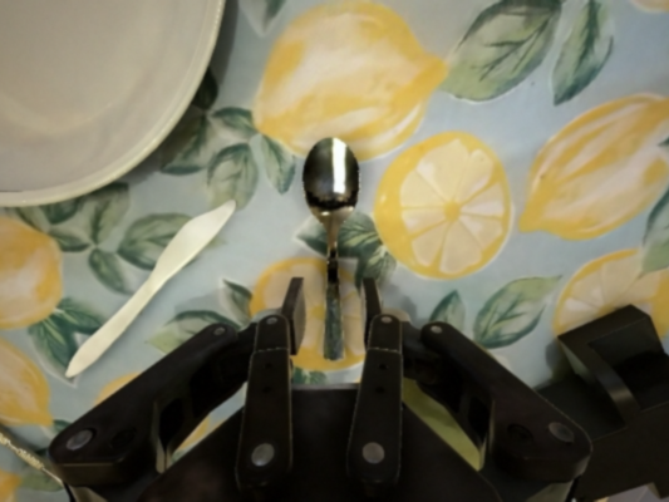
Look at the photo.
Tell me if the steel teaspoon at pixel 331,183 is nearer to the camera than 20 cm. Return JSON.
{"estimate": true}

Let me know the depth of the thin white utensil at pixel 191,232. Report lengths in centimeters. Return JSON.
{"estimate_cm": 17.7}

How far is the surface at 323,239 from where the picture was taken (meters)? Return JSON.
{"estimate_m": 0.178}

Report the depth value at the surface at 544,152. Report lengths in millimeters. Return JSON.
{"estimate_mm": 159}

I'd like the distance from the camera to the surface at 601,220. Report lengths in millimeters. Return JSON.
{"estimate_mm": 169}

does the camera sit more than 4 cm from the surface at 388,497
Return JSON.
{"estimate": true}

